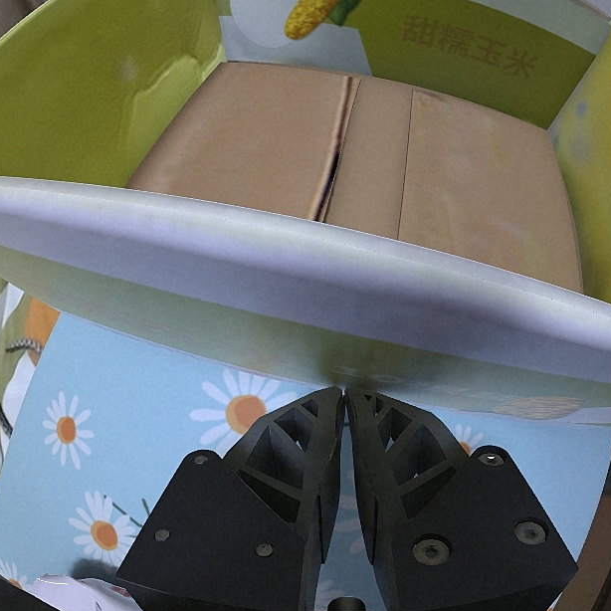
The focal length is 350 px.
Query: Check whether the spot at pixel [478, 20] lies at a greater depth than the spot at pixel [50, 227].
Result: yes
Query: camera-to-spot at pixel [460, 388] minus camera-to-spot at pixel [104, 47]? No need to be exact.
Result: -5cm
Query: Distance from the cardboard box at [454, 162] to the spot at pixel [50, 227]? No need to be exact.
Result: 22cm
